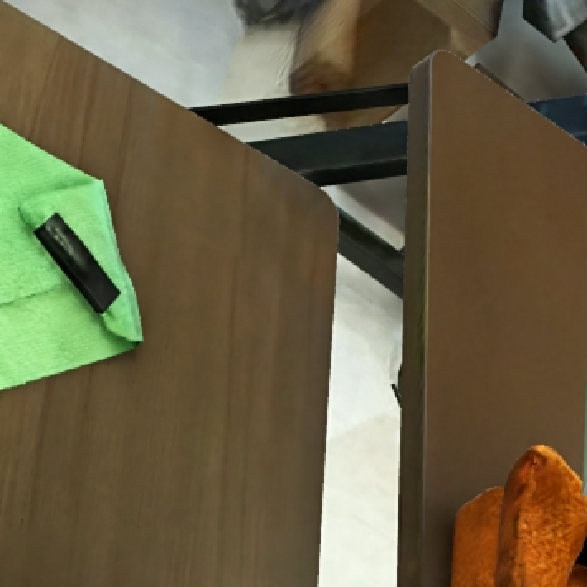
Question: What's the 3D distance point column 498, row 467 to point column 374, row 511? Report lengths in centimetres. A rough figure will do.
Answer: approx. 120 centimetres

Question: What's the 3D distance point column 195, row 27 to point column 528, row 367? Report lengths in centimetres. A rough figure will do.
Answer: approx. 139 centimetres

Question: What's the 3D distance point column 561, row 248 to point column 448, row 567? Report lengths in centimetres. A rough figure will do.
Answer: approx. 22 centimetres

